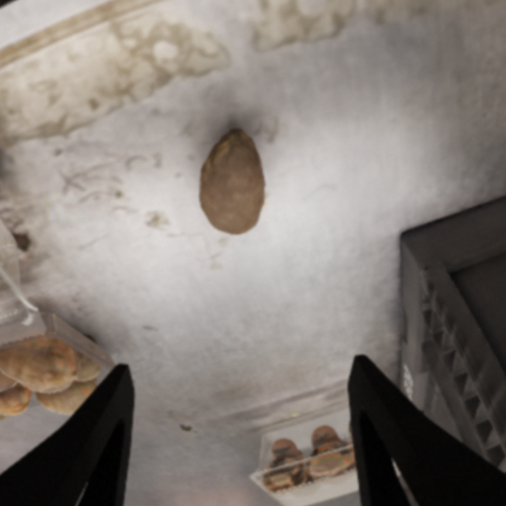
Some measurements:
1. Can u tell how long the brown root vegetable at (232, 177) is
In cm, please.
Around 5.6 cm long.
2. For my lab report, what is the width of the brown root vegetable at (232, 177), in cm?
That'd be about 3.3 cm.
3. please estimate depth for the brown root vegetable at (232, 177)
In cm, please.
Roughly 21.7 cm.
